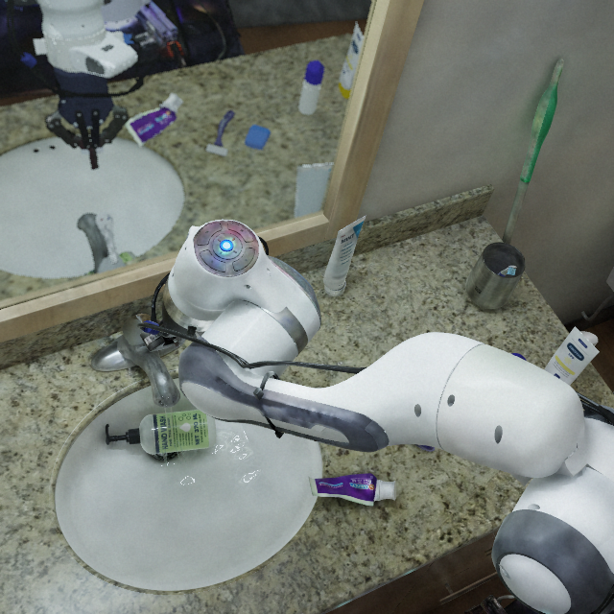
Q1. For this image, determine the depth of the steel cup at pixel column 481, row 275. Report lengths in feet. Roughly is fine.
A1. Approx. 5 feet.

Q2. Say the depth of the spot at pixel column 184, row 227. Report lengths in feet. Roughly is fine.
A2. Approx. 4 feet.

Q3. Guess how far the white lotion tube at pixel column 576, row 357 is from the lens. Report lengths in feet. Roughly is fine.
A3. Approx. 5 feet.

Q4. Estimate the distance that separates the steel cup at pixel column 481, row 275 and the spot at pixel column 184, row 227. Report lengths in feet. Roughly is fine.
A4. Approx. 2 feet.

Q5. Is the camera more than 6 feet away from the spot at pixel column 82, row 161? (Y/N)
A5. N.

Q6. Tell me if the spot at pixel column 497, row 245 is nearer to the camera than 13 feet. (Y/N)
A6. Y.

Q7. Need depth of the spot at pixel column 539, row 271 from the camera. Report lengths in feet. Roughly is fine.
A7. Approx. 7 feet.

